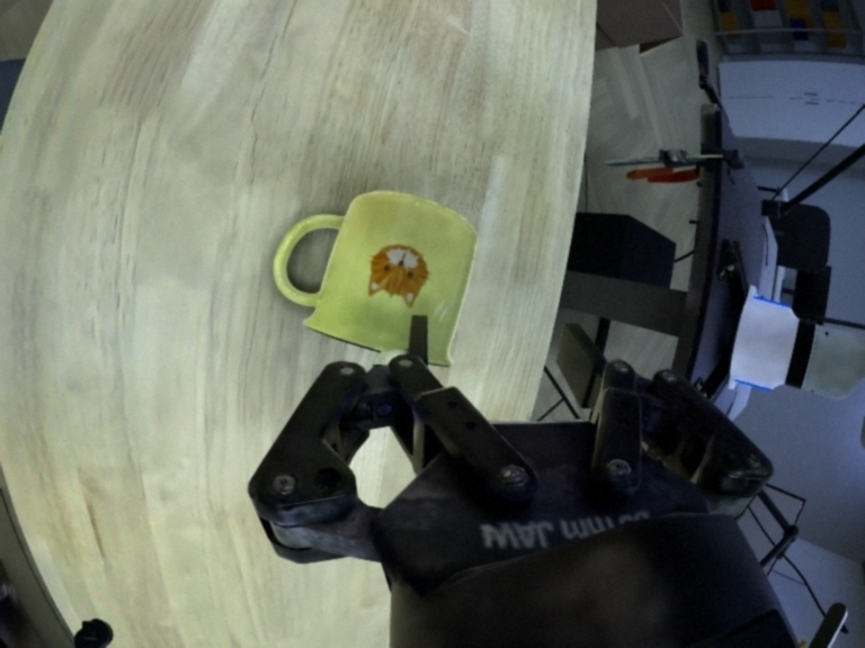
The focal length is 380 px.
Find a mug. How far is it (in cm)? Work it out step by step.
Location: (367, 284)
Endpoints: (355, 345), (392, 191)
Apparent span = √((392 - 355)² + (345 - 191)²) = 158 px
Real span ≈ 8.4 cm
Depth = focal length × real span / apparent span = 380 × 8.4 / 158 = 20.2 cm
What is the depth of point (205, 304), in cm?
21.2
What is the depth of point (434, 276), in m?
0.200
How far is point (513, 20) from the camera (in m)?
0.292
